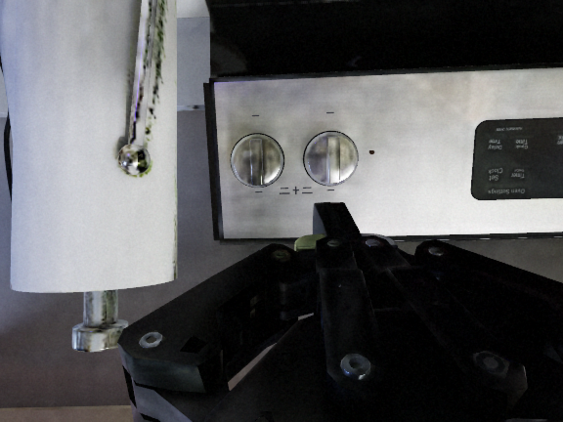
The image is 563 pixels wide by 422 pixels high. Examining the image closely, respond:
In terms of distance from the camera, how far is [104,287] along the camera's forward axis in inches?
8.86

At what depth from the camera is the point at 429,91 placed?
36.0 cm

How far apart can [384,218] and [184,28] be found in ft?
1.092

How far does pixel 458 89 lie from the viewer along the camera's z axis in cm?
35.9

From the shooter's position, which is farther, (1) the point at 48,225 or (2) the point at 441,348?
(1) the point at 48,225

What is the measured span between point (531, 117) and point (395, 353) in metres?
0.363

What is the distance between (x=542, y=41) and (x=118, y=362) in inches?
23.87

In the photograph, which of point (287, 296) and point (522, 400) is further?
point (287, 296)

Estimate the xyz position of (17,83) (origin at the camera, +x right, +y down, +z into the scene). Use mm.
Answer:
(-165, -80, 239)

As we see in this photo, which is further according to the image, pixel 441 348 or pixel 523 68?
pixel 523 68

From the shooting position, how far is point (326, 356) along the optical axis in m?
0.076

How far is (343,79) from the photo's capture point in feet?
1.179

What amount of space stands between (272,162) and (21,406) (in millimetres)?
444

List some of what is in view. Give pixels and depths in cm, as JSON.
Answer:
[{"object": "paper towel holder", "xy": [137, 154], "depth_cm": 22.6}]

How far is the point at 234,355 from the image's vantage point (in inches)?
4.24

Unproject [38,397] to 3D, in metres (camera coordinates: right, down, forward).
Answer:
(-0.304, 0.233, 0.479)

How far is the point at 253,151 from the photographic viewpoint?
35.0 centimetres

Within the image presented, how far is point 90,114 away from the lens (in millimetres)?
227
